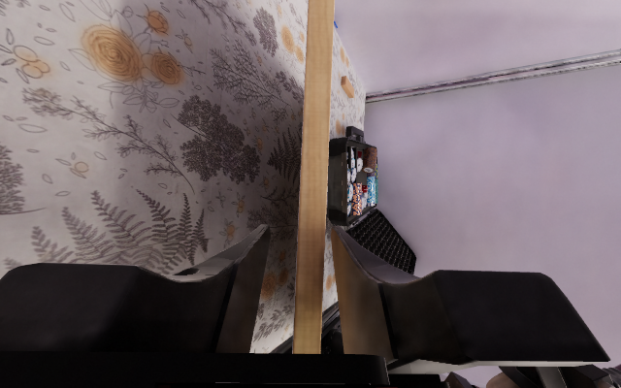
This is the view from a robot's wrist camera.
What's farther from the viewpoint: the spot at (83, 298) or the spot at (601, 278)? spot at (601, 278)
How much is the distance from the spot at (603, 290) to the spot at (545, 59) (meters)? 0.633
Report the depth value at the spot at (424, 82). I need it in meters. 0.805
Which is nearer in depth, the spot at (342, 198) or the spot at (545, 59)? spot at (342, 198)
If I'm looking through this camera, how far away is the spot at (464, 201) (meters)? 0.755
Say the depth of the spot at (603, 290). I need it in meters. 0.594
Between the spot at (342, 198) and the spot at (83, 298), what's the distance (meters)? 0.516
